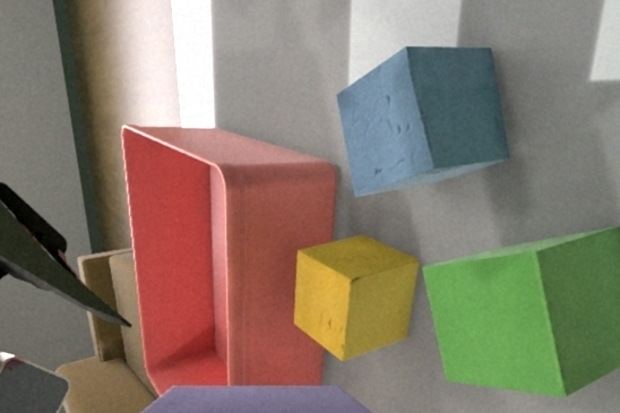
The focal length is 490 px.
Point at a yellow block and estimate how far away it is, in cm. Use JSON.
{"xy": [369, 284], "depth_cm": 31.1}
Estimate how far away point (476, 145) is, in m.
0.246
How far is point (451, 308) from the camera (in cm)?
23.6
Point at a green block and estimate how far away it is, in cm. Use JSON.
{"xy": [559, 297], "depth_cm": 19.8}
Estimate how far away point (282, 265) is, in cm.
38.4
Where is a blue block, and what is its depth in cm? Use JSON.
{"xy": [389, 142], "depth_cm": 25.1}
